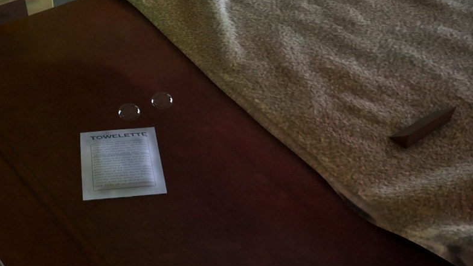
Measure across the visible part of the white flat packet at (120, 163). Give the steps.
Physical size ≈ 6.3 cm
Edge pixels: (81, 166), (160, 160)
Size in the image = √((160 − 81)² + (166 − 160)²) = 79 px
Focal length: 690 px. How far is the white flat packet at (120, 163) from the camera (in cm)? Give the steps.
Depth = focal length × physical size / size in the image = 690 × 6.3 / 79 = 55.0 cm
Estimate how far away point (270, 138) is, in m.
0.573
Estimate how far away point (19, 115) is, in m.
0.591
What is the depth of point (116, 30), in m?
0.688
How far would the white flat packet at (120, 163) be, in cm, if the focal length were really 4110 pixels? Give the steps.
Depth = focal length × physical size / size in the image = 4110 × 6.3 / 79 = 327.8 cm
